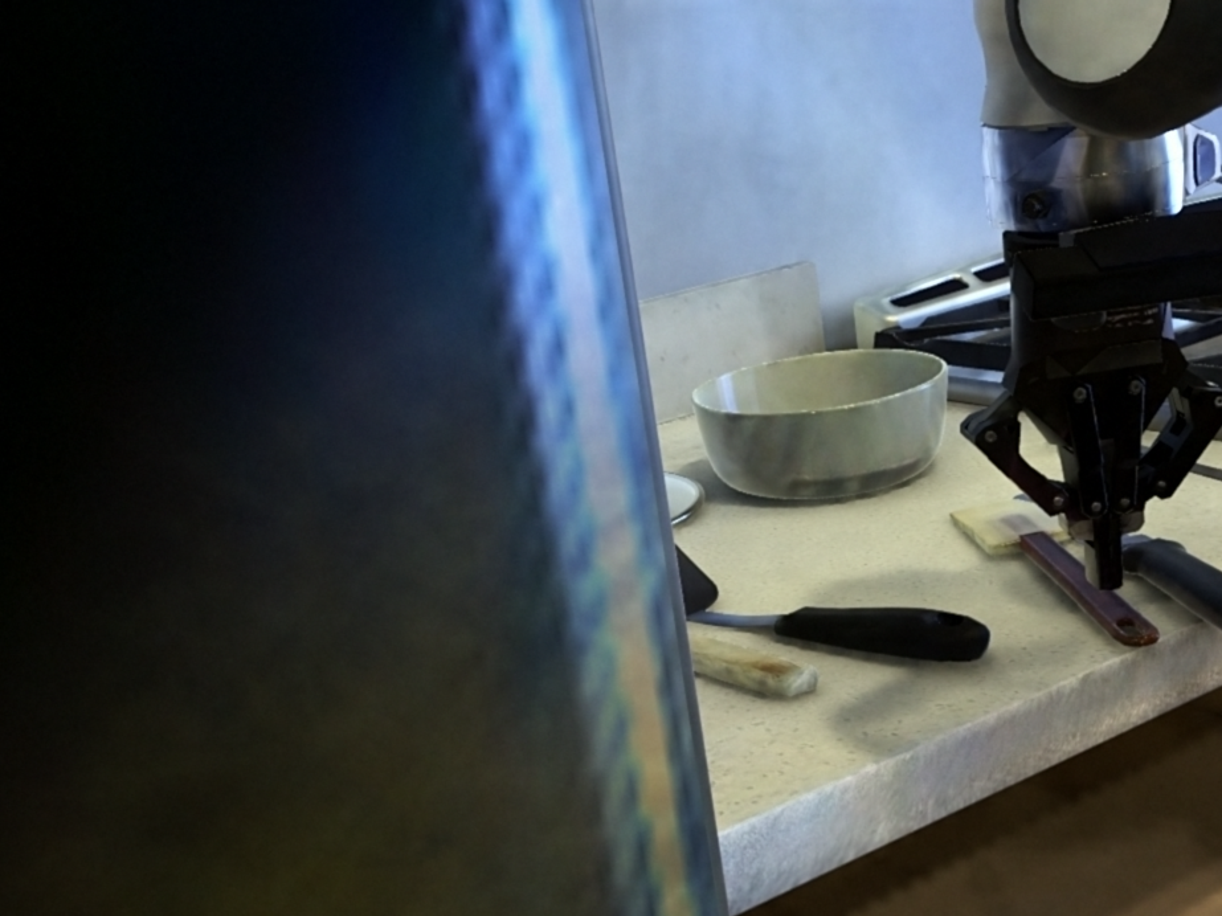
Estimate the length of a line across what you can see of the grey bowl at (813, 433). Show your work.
True size ≈ 16.7 cm
Edges: (701, 440), (946, 410)
Size in pixels = sqrt((946 - 701)^2 + (440 - 410)^2) = 247 px
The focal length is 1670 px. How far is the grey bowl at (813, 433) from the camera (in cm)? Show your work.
Depth = focal length * true size / size in pixels = 1670 * 16.7 / 247 = 112.9 cm
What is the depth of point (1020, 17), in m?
0.625
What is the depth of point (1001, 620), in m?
0.868
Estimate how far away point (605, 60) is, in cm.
134.4
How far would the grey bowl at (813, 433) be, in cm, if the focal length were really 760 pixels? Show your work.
Depth = focal length * true size / size in pixels = 760 * 16.7 / 247 = 51.4 cm
